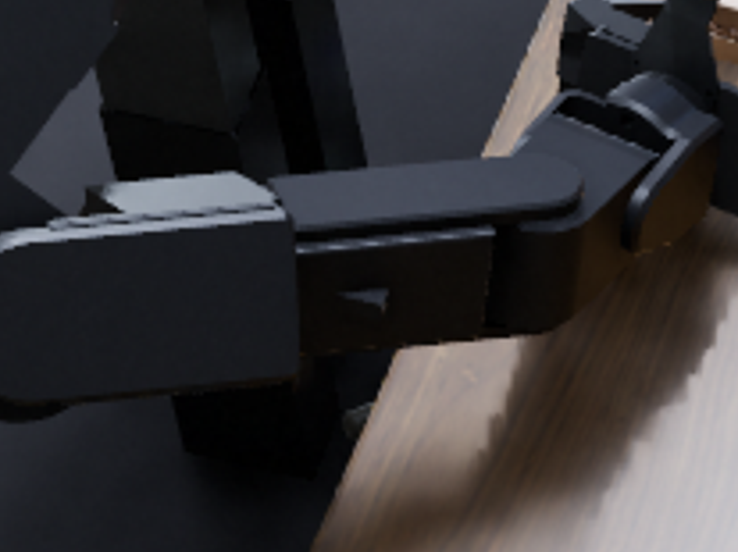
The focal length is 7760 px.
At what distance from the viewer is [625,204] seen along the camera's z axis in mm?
3690

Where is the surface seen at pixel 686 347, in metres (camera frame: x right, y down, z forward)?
(0.155, 0.035, 3.785)

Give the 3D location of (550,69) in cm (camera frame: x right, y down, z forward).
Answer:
(9.1, -10.3, 388.7)

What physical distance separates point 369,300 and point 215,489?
0.896m

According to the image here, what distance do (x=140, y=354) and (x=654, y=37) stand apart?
1.138 ft

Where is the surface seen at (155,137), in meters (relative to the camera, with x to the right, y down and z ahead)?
(-0.117, -0.076, 4.242)

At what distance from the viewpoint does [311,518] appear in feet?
14.731

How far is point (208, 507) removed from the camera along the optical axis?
4.502 meters

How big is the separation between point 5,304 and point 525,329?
0.278 meters

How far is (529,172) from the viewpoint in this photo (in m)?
3.659

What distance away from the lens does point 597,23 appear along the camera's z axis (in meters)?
3.800

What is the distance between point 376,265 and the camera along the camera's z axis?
3.623m

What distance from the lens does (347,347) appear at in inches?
143.61

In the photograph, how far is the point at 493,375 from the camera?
3789mm

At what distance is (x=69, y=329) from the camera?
139.92 inches
